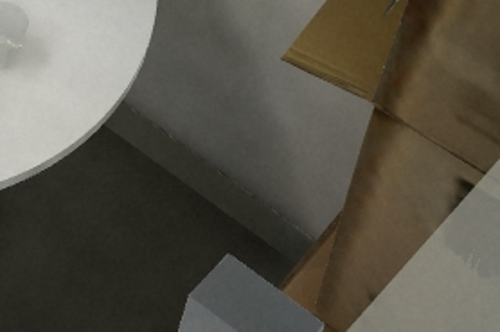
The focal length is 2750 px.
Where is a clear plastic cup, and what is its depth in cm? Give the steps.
Pixel: (2, 47)
Opposite edges: (0, 0), (7, 66)
Size in the image = √((7 − 0)² + (66 − 0)²) = 66 px
True size ≈ 10.4 cm
Depth = focal length × true size / size in the image = 2750 × 10.4 / 66 = 433.3 cm
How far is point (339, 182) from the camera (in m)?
4.838
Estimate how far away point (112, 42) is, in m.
4.395
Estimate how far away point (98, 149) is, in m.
5.173
